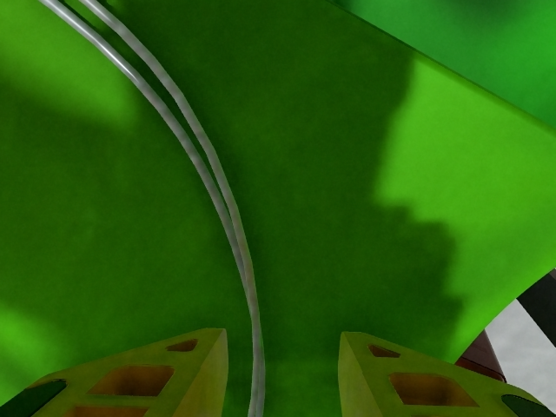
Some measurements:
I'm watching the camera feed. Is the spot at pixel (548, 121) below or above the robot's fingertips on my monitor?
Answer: above
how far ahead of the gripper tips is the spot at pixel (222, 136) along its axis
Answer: 12 mm
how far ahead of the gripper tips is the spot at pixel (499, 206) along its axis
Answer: 14 mm
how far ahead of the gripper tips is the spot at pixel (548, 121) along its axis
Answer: 58 mm
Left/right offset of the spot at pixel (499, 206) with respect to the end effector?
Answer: 49 mm right
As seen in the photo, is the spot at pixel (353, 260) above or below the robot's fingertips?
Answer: above
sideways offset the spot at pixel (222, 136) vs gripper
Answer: 14 mm left
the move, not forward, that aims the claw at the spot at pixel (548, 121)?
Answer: 82 mm right, 41 mm up
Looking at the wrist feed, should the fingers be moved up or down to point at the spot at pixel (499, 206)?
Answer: up
